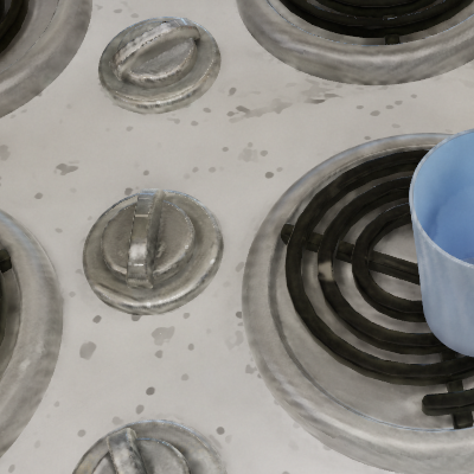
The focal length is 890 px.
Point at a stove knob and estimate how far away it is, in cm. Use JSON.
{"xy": [148, 228], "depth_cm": 32.5}
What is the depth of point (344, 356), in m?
0.295
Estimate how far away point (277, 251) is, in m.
0.327
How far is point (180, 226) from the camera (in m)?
0.334
